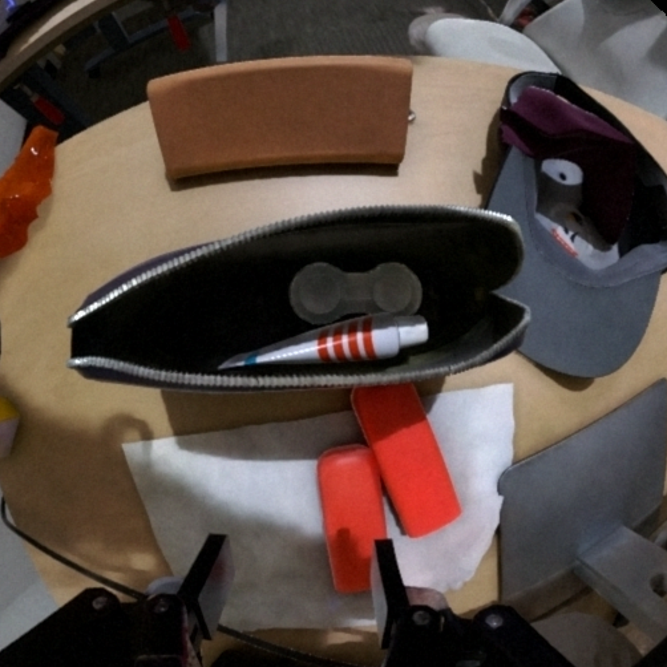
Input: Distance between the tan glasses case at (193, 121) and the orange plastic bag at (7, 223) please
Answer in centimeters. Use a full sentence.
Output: The 3D distance between the tan glasses case at (193, 121) and the orange plastic bag at (7, 223) comes to 18.2cm.
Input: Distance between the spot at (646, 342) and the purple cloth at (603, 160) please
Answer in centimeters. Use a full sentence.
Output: The 3D distance between the spot at (646, 342) and the purple cloth at (603, 160) comes to 18.4cm.
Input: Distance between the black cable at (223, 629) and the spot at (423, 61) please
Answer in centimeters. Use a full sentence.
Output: The 3D distance between the black cable at (223, 629) and the spot at (423, 61) comes to 46.5cm.
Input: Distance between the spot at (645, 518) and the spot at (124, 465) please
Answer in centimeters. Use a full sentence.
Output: The 3D distance between the spot at (645, 518) and the spot at (124, 465) comes to 52.5cm.
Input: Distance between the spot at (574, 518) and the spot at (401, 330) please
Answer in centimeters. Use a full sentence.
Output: The 3D distance between the spot at (574, 518) and the spot at (401, 330) comes to 25.4cm.
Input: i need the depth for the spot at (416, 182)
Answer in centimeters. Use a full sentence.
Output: From where the picture was taken, the spot at (416, 182) is about 21.2cm away.
